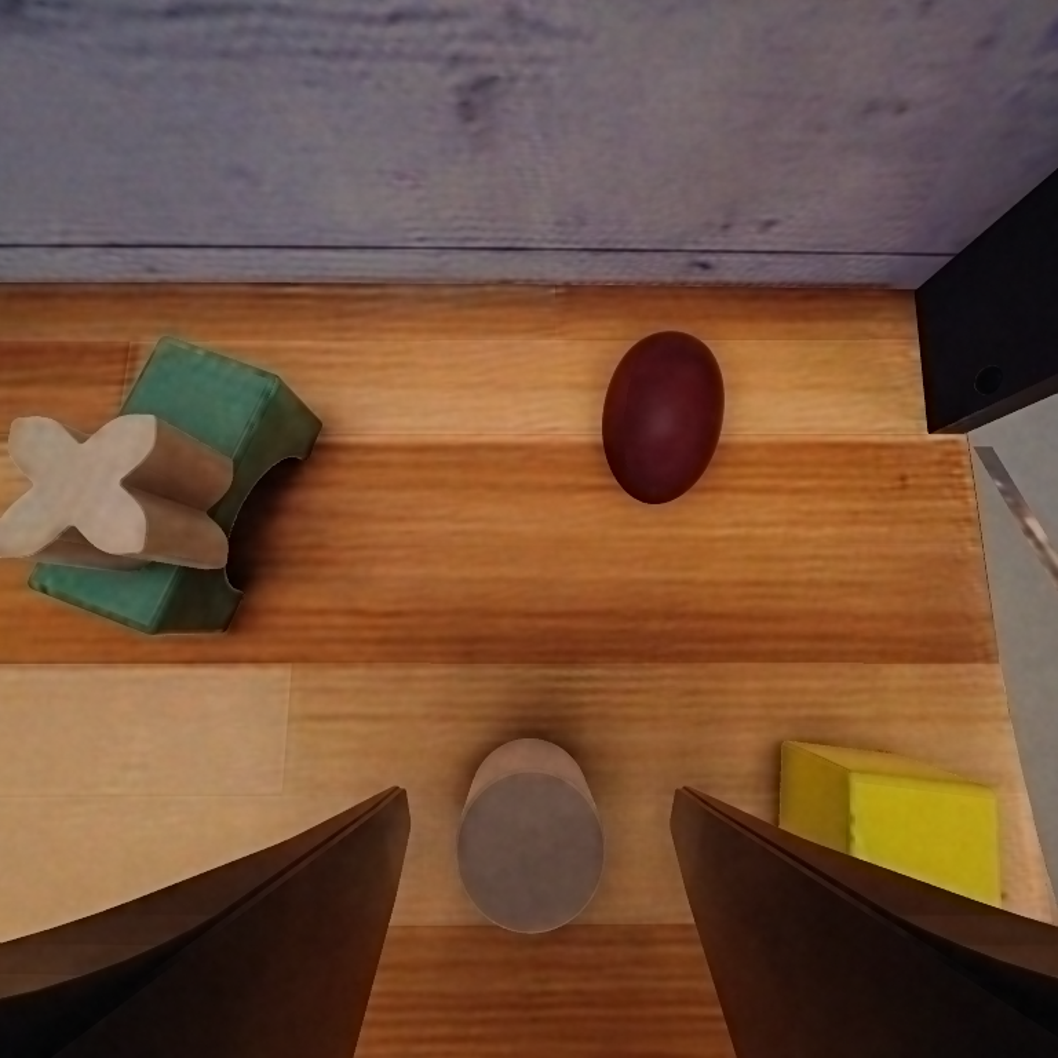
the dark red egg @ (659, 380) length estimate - 4.6 centimetres
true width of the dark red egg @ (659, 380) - 3.1 centimetres
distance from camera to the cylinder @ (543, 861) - 10.0 centimetres
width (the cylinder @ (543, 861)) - 2.8 centimetres
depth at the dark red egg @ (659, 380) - 13.4 centimetres
